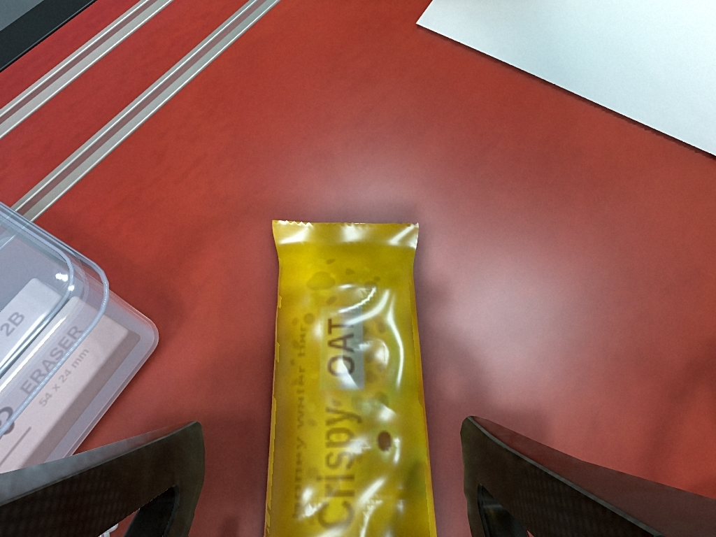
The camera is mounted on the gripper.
Between point [537, 104] and the yellow snack packet at [349, 459], the one that lies farther from the camera is point [537, 104].
The distance separating point [220, 431] and the yellow snack packet at [349, 459] is roughly 0.044 m.
The camera's distance to point [473, 138] comes out to 0.174 m.
